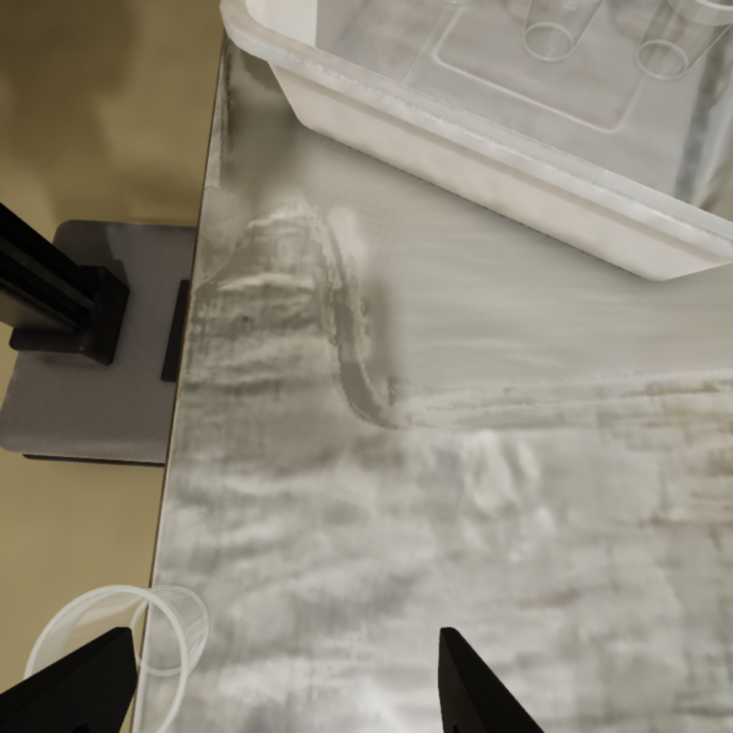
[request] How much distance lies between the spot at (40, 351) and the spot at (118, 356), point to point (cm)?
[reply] approx. 11.3 centimeters
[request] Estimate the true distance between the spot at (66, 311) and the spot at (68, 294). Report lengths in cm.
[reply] approx. 2.9 centimeters
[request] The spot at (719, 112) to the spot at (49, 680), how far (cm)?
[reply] approx. 34.9 centimeters
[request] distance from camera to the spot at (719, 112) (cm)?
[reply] approx. 23.4 centimeters
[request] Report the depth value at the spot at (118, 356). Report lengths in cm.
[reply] approx. 77.3 centimeters
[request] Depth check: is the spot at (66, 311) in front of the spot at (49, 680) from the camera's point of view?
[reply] no
